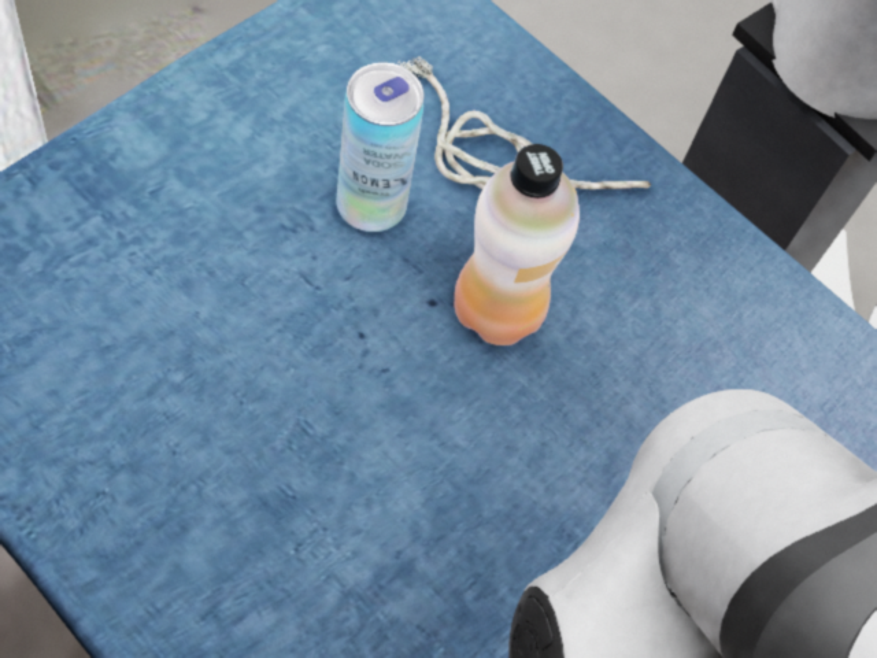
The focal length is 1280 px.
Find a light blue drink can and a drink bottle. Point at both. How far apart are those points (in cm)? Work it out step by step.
Light blue drink can: pixel (367, 100), depth ≈ 90.4 cm
Drink bottle: pixel (510, 280), depth ≈ 89.4 cm
Gap across the image ≈ 16.1 cm
Depth gap = 90.4 - 89.4 = 1.0 cm
Straight-line distance = √(gap across the image² + depth gap²) = √(16.1² + 1.0²) = 16.1 cm
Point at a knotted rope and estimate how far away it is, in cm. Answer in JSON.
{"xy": [448, 148], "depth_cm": 104.0}
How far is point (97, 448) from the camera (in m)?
0.906
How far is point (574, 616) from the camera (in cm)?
53.4
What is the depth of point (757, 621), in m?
0.454
